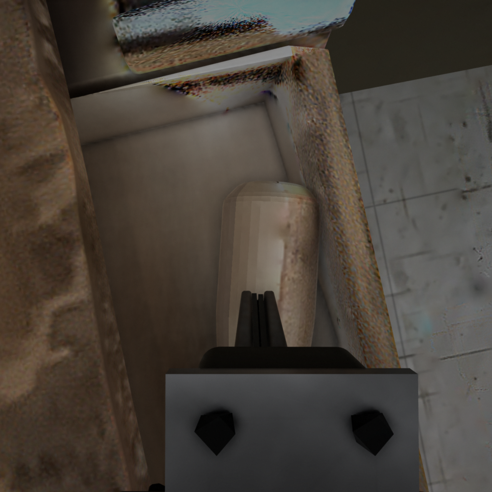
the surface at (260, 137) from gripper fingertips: 14 centimeters
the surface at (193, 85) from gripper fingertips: 14 centimeters
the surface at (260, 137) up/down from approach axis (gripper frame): up 6 centimeters
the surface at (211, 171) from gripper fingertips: 12 centimeters
